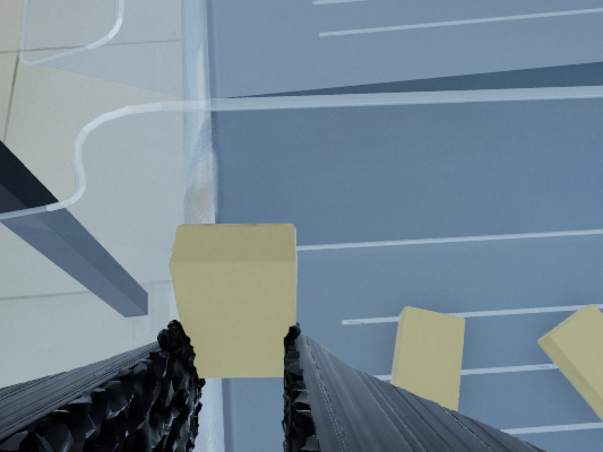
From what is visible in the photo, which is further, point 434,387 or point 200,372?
point 434,387

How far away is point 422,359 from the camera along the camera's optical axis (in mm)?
171

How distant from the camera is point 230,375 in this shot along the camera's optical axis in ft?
0.332

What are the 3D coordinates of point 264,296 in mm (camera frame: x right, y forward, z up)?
(-6, 87, -12)

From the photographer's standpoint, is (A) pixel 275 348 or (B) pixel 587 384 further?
(B) pixel 587 384

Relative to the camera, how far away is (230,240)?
0.086 m

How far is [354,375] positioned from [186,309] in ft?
0.124

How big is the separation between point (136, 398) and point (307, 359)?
23mm

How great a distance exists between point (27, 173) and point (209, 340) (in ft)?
1.728

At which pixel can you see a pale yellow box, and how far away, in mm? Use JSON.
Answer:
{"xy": [256, 261], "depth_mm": 83}

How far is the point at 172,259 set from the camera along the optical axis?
82 mm

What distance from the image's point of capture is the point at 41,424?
0.146 feet

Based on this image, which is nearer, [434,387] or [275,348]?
[275,348]

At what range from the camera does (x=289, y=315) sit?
90 mm

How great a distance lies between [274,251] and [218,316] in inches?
0.64

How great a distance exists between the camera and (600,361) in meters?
0.171

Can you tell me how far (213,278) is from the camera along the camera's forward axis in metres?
0.084

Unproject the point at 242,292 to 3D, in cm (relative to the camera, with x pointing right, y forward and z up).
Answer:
(-1.0, 8.6, -1.1)
